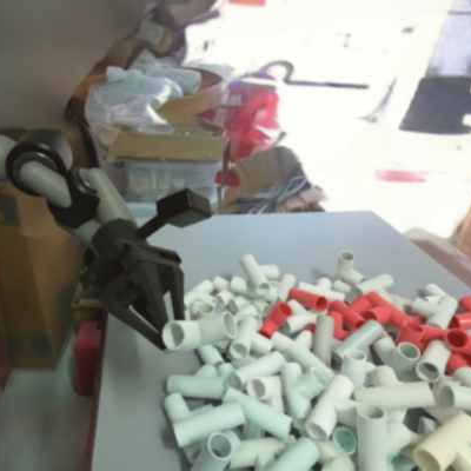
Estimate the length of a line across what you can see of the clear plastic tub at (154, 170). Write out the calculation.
Real size ~ 40.4 cm
Opposite edges: (102, 159), (223, 159)
Size in the image = 223 - 102 = 121 px
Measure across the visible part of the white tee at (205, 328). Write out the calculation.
Real size ~ 6.8 cm
Opposite edges: (162, 339), (235, 321)
Size in the image = sqrt((235 - 162)**2 + (339 - 321)**2) = 75 px
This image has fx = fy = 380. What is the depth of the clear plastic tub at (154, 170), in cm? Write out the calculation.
Depth = focal length * real size / size in the image = 380 * 40.4 / 121 = 126.9 cm
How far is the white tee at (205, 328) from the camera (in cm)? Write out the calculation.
Depth = focal length * real size / size in the image = 380 * 6.8 / 75 = 34.5 cm
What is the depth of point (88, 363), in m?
1.101
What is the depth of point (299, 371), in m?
0.446
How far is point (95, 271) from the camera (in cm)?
37.5
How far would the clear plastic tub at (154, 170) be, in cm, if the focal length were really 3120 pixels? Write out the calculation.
Depth = focal length * real size / size in the image = 3120 * 40.4 / 121 = 1041.7 cm
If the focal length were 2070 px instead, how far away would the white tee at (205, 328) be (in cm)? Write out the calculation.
Depth = focal length * real size / size in the image = 2070 * 6.8 / 75 = 187.7 cm
